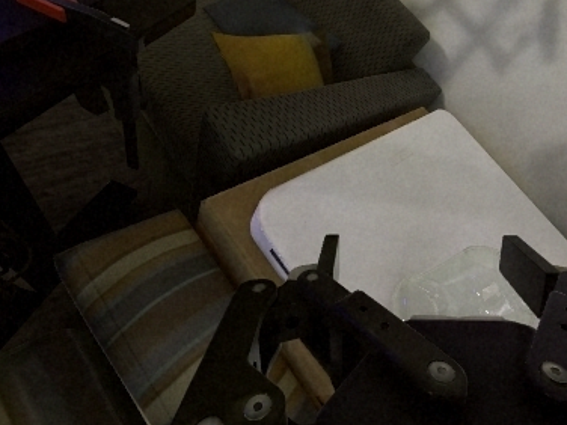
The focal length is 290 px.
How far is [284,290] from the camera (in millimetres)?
119

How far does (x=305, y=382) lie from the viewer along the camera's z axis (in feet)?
1.29

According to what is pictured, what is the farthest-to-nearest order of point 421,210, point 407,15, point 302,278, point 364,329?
point 407,15 → point 421,210 → point 302,278 → point 364,329

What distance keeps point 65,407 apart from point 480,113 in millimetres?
1048

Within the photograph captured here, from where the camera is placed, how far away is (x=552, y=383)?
55 millimetres

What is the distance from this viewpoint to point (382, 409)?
0.218ft

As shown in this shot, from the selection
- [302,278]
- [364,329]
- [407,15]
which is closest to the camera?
[364,329]

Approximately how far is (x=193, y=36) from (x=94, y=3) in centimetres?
51.9

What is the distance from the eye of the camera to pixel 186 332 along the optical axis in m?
0.35

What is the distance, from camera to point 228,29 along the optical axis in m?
0.81

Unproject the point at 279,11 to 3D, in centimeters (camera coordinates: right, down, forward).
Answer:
(0.8, -59.5, 81.0)

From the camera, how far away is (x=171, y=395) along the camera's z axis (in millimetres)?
328

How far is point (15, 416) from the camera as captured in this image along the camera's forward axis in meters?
0.46

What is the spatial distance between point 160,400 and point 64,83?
30.1 cm

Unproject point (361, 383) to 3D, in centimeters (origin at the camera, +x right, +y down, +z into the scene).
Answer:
(2.1, 4.0, 7.3)

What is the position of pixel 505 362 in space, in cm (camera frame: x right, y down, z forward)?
(5.9, 3.9, 6.8)

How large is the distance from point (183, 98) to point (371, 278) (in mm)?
577

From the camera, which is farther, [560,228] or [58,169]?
[58,169]

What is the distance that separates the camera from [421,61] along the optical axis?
2.680ft

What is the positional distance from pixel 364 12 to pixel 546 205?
791 mm

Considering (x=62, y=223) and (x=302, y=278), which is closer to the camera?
(x=302, y=278)

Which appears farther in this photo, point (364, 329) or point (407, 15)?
point (407, 15)

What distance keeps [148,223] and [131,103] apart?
0.15m
